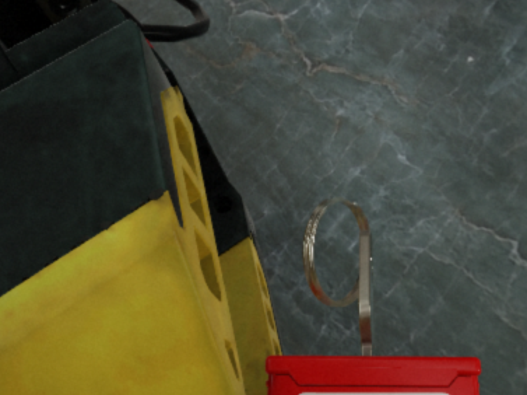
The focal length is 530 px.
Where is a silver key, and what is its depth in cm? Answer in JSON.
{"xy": [366, 264], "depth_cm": 10.0}
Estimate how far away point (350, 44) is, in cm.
27.2
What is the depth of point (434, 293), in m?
0.20
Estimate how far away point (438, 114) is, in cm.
23.5
